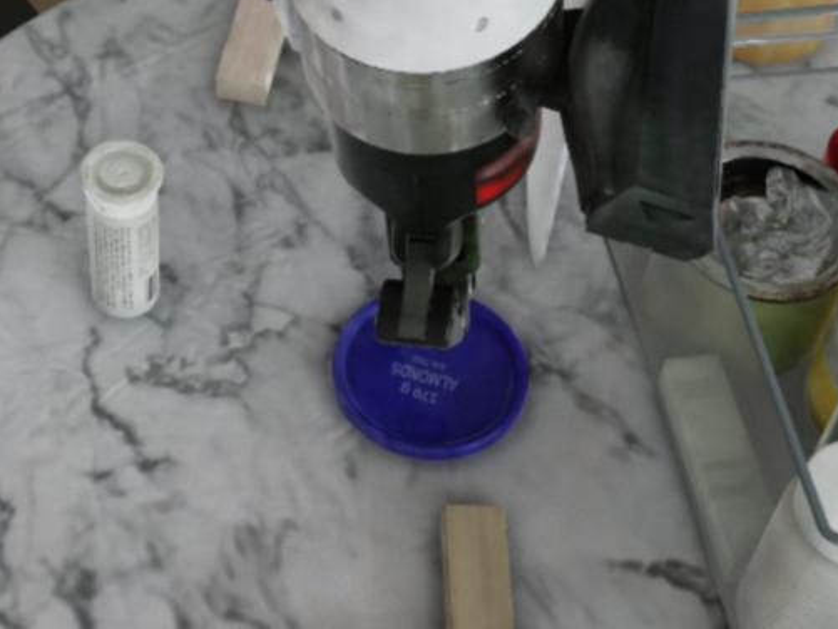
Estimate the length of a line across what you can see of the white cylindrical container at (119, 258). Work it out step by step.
Actual span ~ 2.9 cm
Edge pixels: (90, 260), (158, 256)
Span in pixels = sqrt((158 - 90)**2 + (260 - 256)**2) = 68 px
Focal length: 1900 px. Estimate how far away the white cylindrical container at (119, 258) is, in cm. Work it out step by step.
Distance from the camera = focal length * actual span / span in pixels = 1900 * 2.9 / 68 = 81.0 cm
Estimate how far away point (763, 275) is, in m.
0.814
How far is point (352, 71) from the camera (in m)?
0.587
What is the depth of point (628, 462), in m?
0.819
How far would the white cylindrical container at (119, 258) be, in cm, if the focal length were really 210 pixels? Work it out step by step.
Distance from the camera = focal length * actual span / span in pixels = 210 * 2.9 / 68 = 9.0 cm
